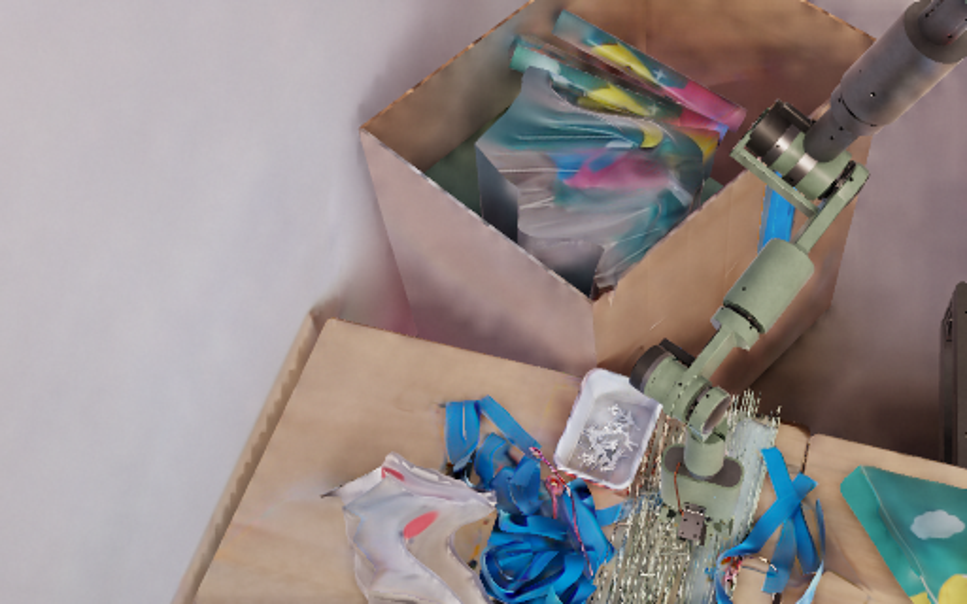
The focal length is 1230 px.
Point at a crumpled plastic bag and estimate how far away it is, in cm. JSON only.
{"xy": [422, 525], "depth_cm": 159.3}
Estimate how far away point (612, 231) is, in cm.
166.7
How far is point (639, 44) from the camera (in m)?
2.31
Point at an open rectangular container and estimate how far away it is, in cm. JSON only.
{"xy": [590, 448], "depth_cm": 175.4}
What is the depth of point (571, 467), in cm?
175.1
